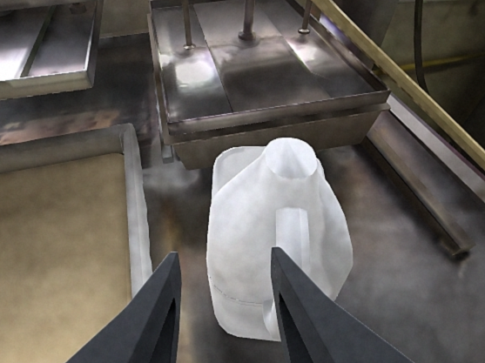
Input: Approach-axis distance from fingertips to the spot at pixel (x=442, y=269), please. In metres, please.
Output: about 0.197 metres
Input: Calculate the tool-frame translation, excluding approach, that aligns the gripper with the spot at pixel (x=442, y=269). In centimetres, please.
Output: right by 29.5 centimetres, then down by 22.5 centimetres
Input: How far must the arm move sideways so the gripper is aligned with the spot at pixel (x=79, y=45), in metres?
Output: left by 0.196 metres
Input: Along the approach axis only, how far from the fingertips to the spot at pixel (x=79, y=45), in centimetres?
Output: about 37.6 centimetres
